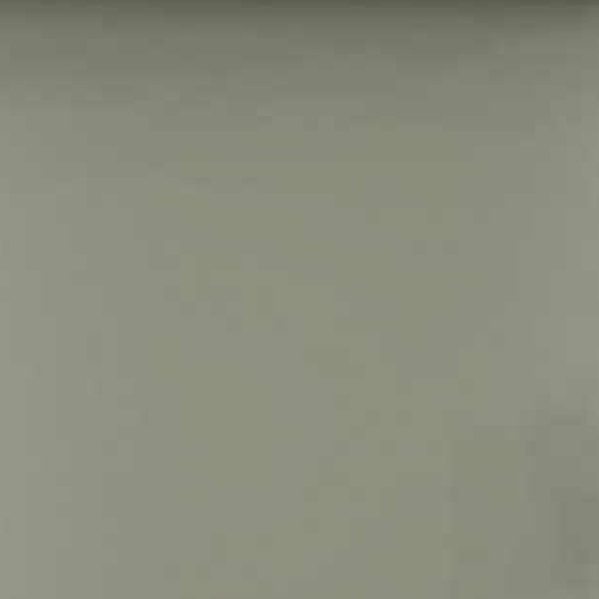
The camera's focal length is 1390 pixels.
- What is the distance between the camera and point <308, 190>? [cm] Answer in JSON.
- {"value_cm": 7.6}
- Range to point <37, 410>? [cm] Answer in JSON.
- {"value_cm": 7.6}
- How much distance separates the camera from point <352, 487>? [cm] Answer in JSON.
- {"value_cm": 7.9}
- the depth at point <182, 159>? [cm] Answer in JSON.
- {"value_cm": 7.6}
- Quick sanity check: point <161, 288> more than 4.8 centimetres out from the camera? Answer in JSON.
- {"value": true}
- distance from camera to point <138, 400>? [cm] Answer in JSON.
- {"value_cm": 7.8}
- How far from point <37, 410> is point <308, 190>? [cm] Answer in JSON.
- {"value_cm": 1.9}
